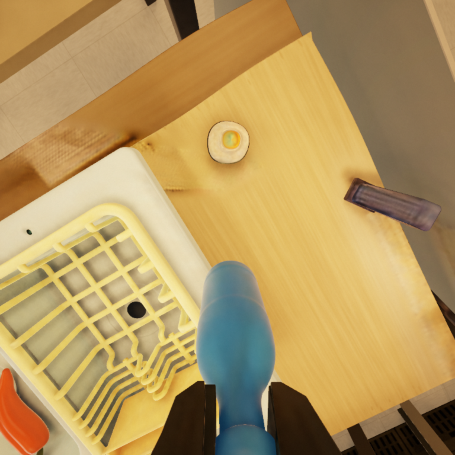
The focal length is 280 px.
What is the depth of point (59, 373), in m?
0.218
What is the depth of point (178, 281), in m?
0.187
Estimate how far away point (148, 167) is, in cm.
18.6
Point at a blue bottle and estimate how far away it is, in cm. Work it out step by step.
Pixel: (225, 311)
Opposite edges: (196, 358), (275, 357)
Span in pixels = √((275 - 196)² + (358 - 357)²) = 79 px
Real span ≈ 2.8 cm
Depth = focal length · real span / span in pixels = 280 · 2.8 / 79 = 9.9 cm
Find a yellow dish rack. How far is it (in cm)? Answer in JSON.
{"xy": [135, 422], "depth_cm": 22.2}
